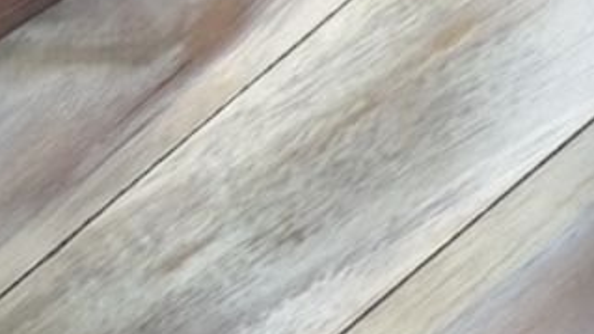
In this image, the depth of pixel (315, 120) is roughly 26.0 centimetres.
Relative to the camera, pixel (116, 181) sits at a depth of 25.1 centimetres.
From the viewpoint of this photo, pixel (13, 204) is 24.6 centimetres away.
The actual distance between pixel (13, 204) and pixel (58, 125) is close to 2.5 centimetres.
